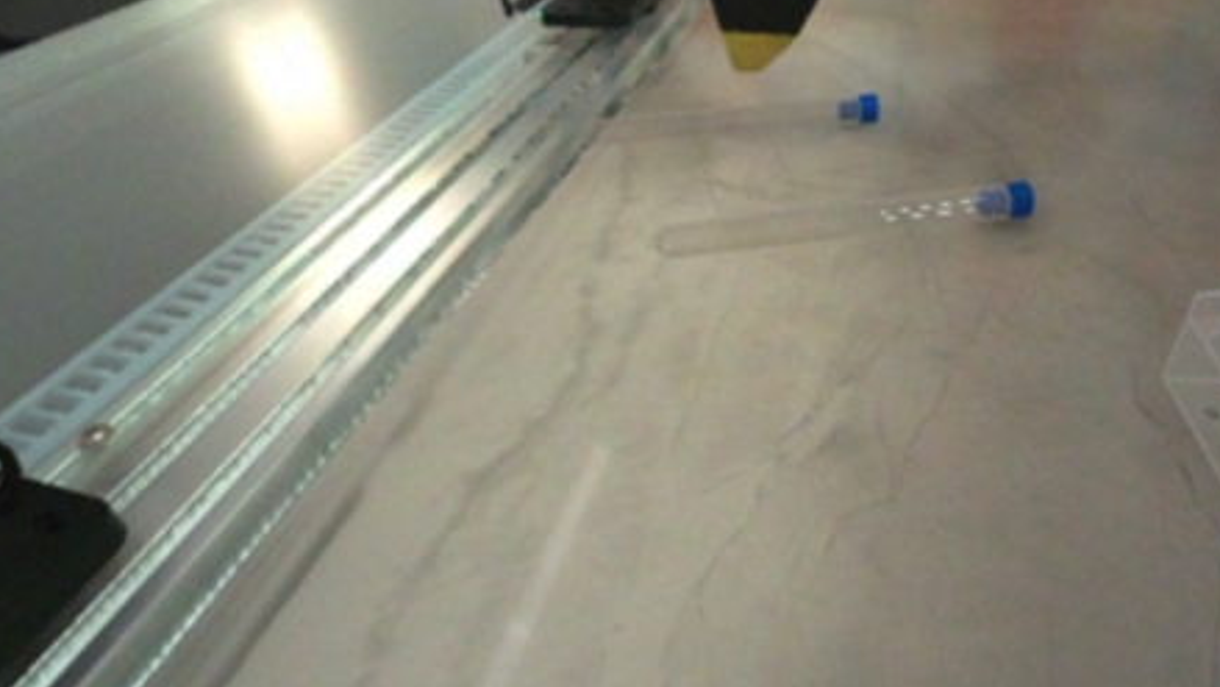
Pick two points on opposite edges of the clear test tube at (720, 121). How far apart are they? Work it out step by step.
True span ≈ 15.1 cm
Edge pixels: (583, 133), (861, 109)
Span in pixels = √((861 - 583)² + (133 - 109)²) = 279 px
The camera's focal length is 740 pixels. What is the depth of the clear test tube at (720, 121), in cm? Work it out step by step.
Depth = focal length × true span / span in pixels = 740 × 15.1 / 279 = 40.1 cm
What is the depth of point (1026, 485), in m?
0.216
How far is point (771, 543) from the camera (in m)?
0.209
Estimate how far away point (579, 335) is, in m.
0.288
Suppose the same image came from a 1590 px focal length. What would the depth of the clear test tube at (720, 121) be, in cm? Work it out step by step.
Depth = focal length × true span / span in pixels = 1590 × 15.1 / 279 = 86.1 cm
